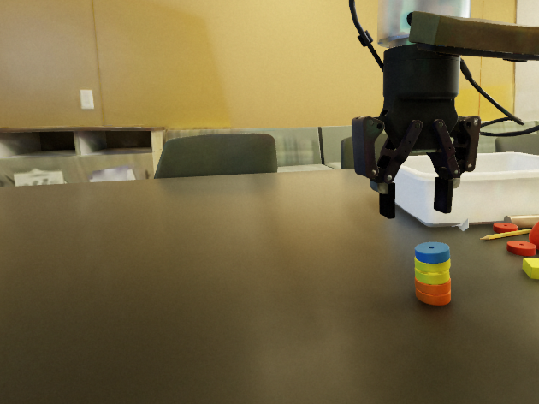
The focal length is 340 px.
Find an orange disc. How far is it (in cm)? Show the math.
Location: (429, 290)
Opposite edges: (414, 285), (450, 286)
Span in the image = √((450 − 414)² + (286 − 285)²) = 36 px
Real span ≈ 3.5 cm
Distance = focal length × real span ÷ span in the image = 340 × 3.5 ÷ 36 = 33.1 cm
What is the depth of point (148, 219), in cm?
67.8
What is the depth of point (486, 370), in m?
0.254
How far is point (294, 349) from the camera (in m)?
0.281
